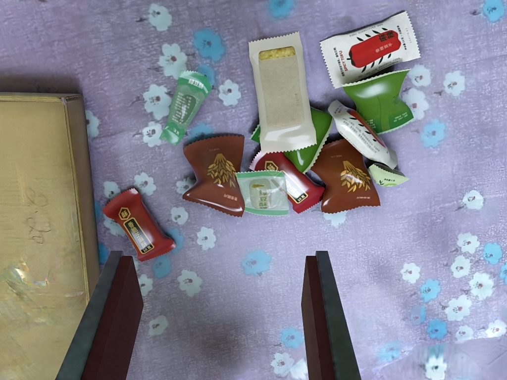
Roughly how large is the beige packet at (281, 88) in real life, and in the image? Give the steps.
Physical size: about 9.3 cm
Endpoints: (275, 37), (289, 151)
Size in pixels = sqrt((289 - 275)^2 + (151 - 37)^2) = 115 px
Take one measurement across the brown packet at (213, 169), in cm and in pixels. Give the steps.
Physical size: about 6.0 cm
Endpoints: (213, 137), (213, 208)
Size in pixels = 208 - 137 = 71 px
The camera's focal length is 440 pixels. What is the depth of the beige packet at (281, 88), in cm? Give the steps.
Distance = focal length * physical size / size in pixels = 440 * 9.3 / 115 = 35.6 cm
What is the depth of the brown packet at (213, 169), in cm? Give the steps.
Distance = focal length * physical size / size in pixels = 440 * 6.0 / 71 = 37.2 cm
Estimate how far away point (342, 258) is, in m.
0.411
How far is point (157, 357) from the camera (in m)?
0.436
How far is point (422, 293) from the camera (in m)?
0.422
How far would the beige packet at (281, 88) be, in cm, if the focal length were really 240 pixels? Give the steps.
Distance = focal length * physical size / size in pixels = 240 * 9.3 / 115 = 19.4 cm
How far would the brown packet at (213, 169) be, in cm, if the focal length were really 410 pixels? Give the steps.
Distance = focal length * physical size / size in pixels = 410 * 6.0 / 71 = 34.6 cm
